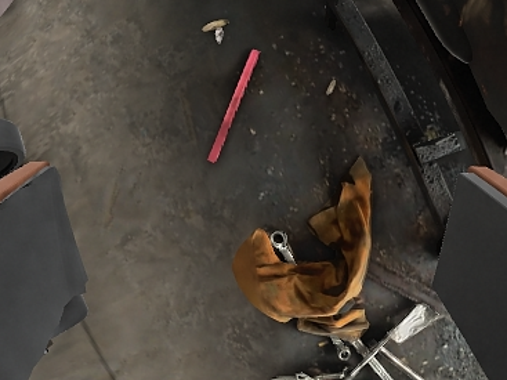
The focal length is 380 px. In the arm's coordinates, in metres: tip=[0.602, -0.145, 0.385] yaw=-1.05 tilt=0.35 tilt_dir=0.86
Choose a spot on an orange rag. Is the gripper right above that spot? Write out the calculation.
Orange rag: at (347, 231)
Going straight down, the gripper lands at: (295, 180)
Gap right in the picture ≈ 0.069 m
Gap up in the picture ≈ -0.064 m
Picture right, in the arm's axes = (cos(yaw), sin(yaw)) = (cos(-1.05), sin(-1.05)) = (0.498, -0.867)
Picture up, in the arm's axes = (-sin(yaw), cos(yaw)) = (0.867, 0.498)
Move = gap right × picture right + gap up × picture up = 0.069 × (0.498, -0.867) + (-0.064) × (0.867, 0.498) = (-0.021, -0.092) m
New position = tip + move = (0.602, -0.145) + (-0.021, -0.092) = (0.581, -0.237) m
Distance to move = √((-0.021)² + (-0.092)²) = 0.094 m
Lined up (within 0.02 m)? 0.094 ≥ 0.02, so no
